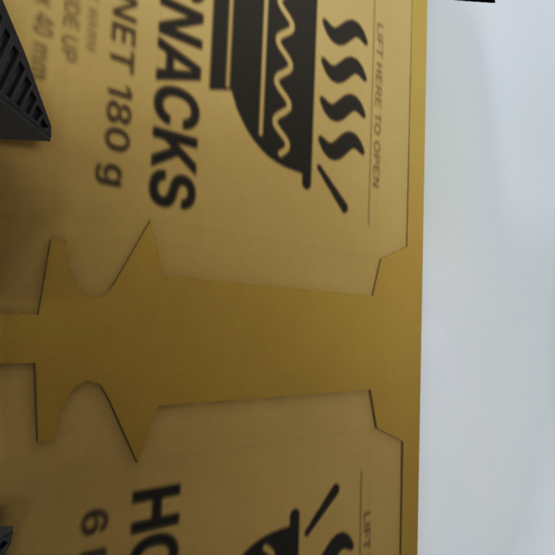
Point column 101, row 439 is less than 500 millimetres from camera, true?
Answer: yes
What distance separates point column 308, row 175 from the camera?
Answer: around 281 millimetres
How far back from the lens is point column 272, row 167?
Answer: around 265 millimetres
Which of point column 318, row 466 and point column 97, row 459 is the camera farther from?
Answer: point column 318, row 466
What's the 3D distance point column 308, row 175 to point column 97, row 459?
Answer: around 151 millimetres
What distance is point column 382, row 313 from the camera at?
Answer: around 315 millimetres
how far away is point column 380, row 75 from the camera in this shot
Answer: around 321 millimetres
